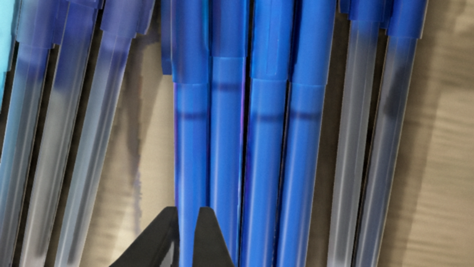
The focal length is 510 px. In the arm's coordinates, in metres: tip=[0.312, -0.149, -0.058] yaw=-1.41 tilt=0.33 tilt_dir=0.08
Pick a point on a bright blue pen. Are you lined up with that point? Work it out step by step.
Bright blue pen: pixel (304, 33)
Going straight down, the gripper lands at: (196, 180)
Gap right in the image ≈ 0.034 m
Gap up in the image ≈ 0.048 m
Image right, in the arm's axes = (cos(yaw), sin(yaw)) = (cos(-1.41), sin(-1.41)) = (0.160, -0.987)
Image up, in the arm's axes = (-sin(yaw), cos(yaw)) = (0.987, 0.160)
Move = gap right × image right + gap up × image up = 0.034 × (0.160, -0.987) + 0.048 × (0.987, 0.160) = (0.053, -0.026) m
Goal = tip + move = (0.312, -0.149) + (0.053, -0.026) = (0.365, -0.175) m
Distance to move = √(0.053² + (-0.026)²) = 0.059 m
Lined up (within 0.02 m)? 0.059 ≥ 0.02, so no
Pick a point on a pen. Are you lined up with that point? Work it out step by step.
Pen: pixel (23, 110)
Going straight down, the gripper lands at: (196, 180)
Gap right in the image ≈ -0.055 m
Gap up in the image ≈ 0.023 m
Image right, in the arm's axes = (cos(yaw), sin(yaw)) = (cos(-1.41), sin(-1.41)) = (0.160, -0.987)
Image up, in the arm's axes = (-sin(yaw), cos(yaw)) = (0.987, 0.160)
Move = gap right × image right + gap up × image up = -0.055 × (0.160, -0.987) + 0.023 × (0.987, 0.160) = (0.014, 0.058) m
Goal = tip + move = (0.312, -0.149) + (0.014, 0.058) = (0.326, -0.091) m
Distance to move = √(0.014² + 0.058²) = 0.060 m
Lined up (within 0.02 m)? 0.060 ≥ 0.02, so no
